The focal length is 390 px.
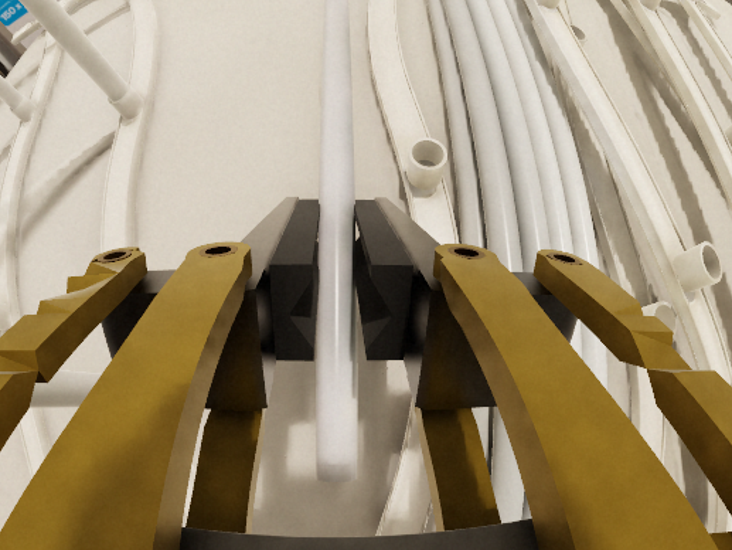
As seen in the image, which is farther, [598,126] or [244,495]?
[598,126]

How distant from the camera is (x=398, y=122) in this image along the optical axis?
0.530ft

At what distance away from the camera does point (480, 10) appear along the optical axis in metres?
0.161

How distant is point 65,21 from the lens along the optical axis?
10.8 centimetres

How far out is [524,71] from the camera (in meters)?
0.161

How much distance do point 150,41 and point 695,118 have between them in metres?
0.303

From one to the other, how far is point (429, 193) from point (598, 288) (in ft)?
0.355

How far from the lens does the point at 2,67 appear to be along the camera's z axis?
683 millimetres

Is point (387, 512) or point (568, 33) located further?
point (568, 33)

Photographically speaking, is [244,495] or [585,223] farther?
[585,223]

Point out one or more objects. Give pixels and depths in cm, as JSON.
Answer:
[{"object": "outer pole", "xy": [332, 184], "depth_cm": 12.0}]

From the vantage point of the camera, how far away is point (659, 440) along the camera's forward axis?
12.0 cm

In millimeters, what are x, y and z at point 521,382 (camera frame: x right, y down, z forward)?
(12, 8, 28)

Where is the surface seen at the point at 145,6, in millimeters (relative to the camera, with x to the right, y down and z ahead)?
(-151, -201, 204)

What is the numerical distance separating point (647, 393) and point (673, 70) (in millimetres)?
158

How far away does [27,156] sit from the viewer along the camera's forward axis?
18.1cm

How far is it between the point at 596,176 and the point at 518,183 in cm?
5.2

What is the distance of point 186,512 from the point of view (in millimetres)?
122
